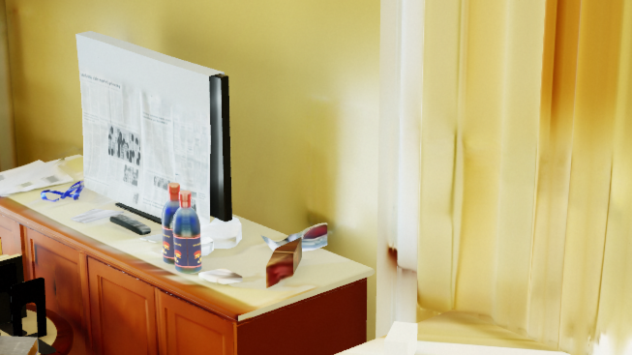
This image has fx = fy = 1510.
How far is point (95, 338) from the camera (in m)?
4.674
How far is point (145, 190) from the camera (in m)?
4.788
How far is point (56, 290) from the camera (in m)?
4.842
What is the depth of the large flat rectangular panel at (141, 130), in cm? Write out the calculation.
True size ≈ 51.9 cm
Edge pixels: (134, 208), (150, 49)
Apparent size = sqrt((150 - 134)^2 + (208 - 49)^2) = 160 px
Depth = focal length * true size / apparent size = 1510 * 51.9 / 160 = 489.8 cm
